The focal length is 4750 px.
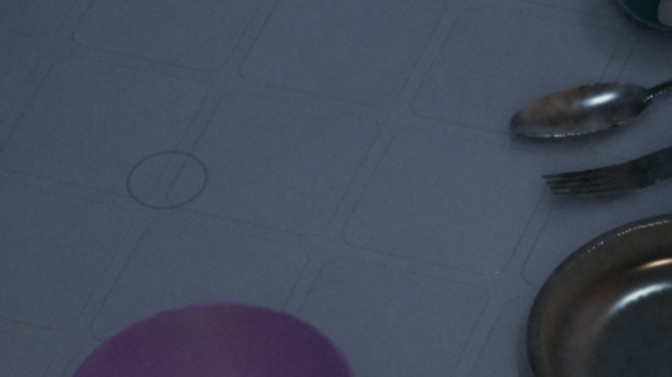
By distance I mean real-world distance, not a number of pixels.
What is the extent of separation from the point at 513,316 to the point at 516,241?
56 mm

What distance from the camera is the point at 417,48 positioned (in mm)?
2650

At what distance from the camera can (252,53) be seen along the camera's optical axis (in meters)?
2.661

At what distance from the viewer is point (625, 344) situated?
2.473 meters

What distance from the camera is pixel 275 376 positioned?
7.991 ft

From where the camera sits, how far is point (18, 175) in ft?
8.564

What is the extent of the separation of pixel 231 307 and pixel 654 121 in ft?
0.973

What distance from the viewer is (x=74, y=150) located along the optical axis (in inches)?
103.13

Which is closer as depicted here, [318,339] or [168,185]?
[318,339]

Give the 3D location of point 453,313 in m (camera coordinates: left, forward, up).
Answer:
(-0.062, 2.503, -0.066)

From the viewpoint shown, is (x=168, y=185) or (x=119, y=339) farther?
(x=168, y=185)

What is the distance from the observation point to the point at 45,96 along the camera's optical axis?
2653 millimetres

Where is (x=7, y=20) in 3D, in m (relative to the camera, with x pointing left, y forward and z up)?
(0.187, 2.701, 0.096)

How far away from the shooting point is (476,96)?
2.619m

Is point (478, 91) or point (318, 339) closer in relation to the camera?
point (318, 339)

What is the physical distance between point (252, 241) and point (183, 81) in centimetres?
13.5

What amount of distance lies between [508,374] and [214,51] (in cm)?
30.6
